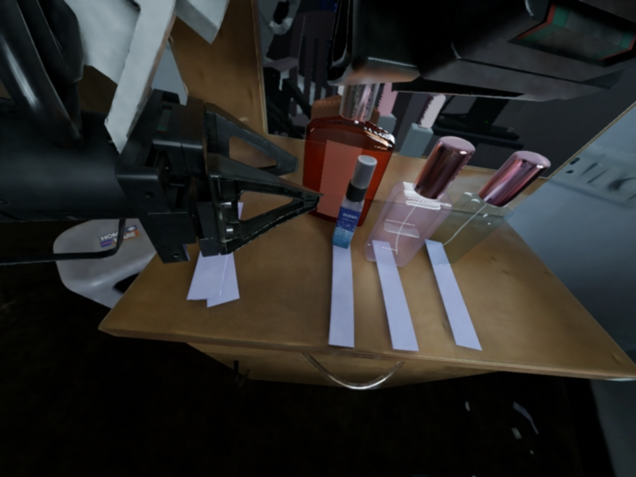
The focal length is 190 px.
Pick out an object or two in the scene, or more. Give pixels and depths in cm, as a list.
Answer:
- pink perfume bottle (406,228): 13.6 cm
- white paper strip (338,318): 13.4 cm
- wooden furniture (253,366): 33.1 cm

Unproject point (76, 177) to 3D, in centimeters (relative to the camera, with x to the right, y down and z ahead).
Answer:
(-10.9, -2.7, 8.4)

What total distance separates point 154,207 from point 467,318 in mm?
213

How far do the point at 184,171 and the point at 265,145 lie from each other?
7.1 centimetres

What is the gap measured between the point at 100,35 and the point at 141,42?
0.079 feet

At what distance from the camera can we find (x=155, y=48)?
68 millimetres

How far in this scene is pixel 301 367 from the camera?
0.308 meters

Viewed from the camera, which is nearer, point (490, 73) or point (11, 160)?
point (490, 73)

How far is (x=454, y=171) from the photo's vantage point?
0.103m

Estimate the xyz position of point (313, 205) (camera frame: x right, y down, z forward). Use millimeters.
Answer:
(-3, -27, 149)

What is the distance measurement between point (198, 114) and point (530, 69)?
14.6cm

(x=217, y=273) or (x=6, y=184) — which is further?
(x=217, y=273)

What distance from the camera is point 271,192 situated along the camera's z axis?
0.113m

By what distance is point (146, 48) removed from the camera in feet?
0.220

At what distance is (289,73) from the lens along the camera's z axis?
14.7cm

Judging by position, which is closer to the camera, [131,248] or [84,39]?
[84,39]

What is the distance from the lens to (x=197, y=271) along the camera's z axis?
140 mm

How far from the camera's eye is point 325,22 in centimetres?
12.7
